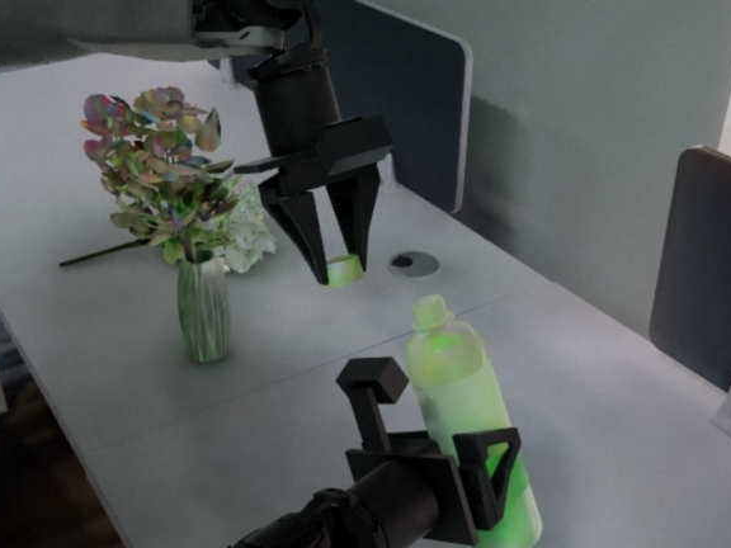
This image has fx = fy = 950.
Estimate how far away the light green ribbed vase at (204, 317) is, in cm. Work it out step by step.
Actual size ≈ 12.7 cm
Endpoints: (204, 248), (204, 361)
Size in the image = 361 - 248 = 113 px
Distance = focal length × actual size / size in the image = 950 × 12.7 / 113 = 106.8 cm
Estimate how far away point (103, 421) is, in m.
0.967
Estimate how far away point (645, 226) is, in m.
1.243
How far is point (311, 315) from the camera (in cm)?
113.0
